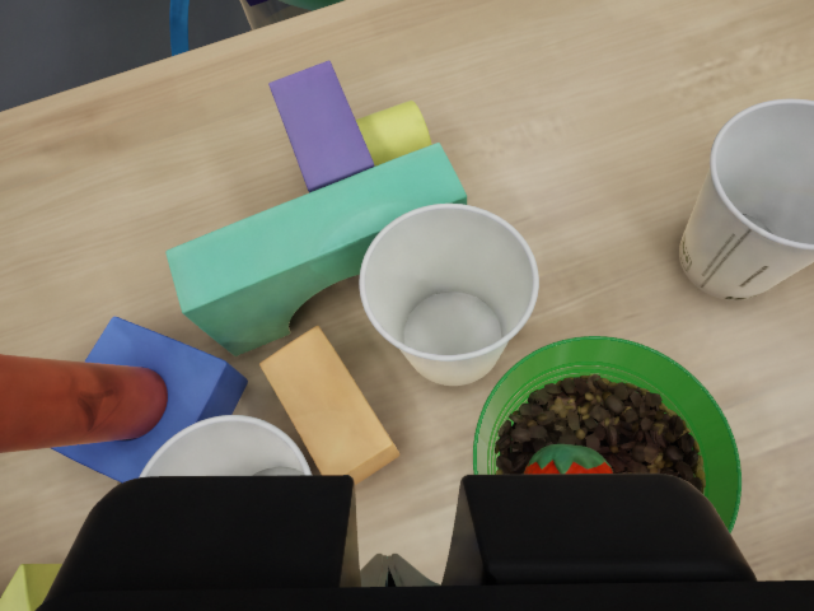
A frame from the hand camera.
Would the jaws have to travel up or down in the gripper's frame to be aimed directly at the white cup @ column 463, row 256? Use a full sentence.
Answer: In gripper coordinates, the vertical direction toward the white cup @ column 463, row 256 is down.
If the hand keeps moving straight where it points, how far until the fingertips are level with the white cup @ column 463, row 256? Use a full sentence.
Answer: Depth-wise, along the approach, the white cup @ column 463, row 256 lies in front of the fingers by 206 mm.
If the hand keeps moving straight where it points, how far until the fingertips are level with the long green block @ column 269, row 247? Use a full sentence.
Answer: Depth-wise, along the approach, the long green block @ column 269, row 247 lies in front of the fingers by 193 mm.
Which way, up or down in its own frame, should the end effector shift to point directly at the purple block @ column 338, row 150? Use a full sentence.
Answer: For pointing at the purple block @ column 338, row 150, the required vertical shift in the gripper's frame is up.
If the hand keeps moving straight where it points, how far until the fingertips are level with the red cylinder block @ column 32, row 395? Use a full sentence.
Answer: Depth-wise, along the approach, the red cylinder block @ column 32, row 395 lies in front of the fingers by 93 mm.
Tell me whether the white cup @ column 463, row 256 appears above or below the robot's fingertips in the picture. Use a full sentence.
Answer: The white cup @ column 463, row 256 appears above the robot's fingertips in the picture.
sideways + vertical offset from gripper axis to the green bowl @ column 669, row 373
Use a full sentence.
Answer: To center the green bowl @ column 669, row 373 on the tool axis, the gripper moves 139 mm right and 51 mm down.
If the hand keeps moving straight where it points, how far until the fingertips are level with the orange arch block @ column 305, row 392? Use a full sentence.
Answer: Depth-wise, along the approach, the orange arch block @ column 305, row 392 lies in front of the fingers by 166 mm.
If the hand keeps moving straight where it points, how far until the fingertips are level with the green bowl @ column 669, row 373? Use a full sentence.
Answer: Depth-wise, along the approach, the green bowl @ column 669, row 373 lies in front of the fingers by 151 mm.
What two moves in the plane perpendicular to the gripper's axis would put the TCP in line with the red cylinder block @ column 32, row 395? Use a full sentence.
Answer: To line the gripper up with the red cylinder block @ column 32, row 395 in its own frame, it should move 130 mm left and 13 mm down.
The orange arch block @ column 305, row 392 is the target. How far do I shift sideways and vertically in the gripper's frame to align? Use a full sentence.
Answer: The alignment correction needed for the orange arch block @ column 305, row 392 in gripper coordinates is 40 mm left and 68 mm down.
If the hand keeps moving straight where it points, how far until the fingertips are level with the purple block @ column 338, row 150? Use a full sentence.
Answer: Depth-wise, along the approach, the purple block @ column 338, row 150 lies in front of the fingers by 231 mm.
